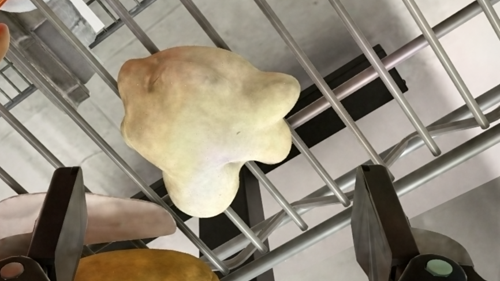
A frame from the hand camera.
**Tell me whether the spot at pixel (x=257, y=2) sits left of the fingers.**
No.

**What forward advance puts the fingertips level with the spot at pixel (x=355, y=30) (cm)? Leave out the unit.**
4.5

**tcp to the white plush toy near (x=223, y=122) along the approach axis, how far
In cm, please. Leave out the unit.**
1.3

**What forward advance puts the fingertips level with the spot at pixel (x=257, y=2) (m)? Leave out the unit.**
0.046

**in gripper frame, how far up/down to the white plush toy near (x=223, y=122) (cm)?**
1.0 up

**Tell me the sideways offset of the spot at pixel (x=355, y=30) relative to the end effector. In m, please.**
0.047 to the right

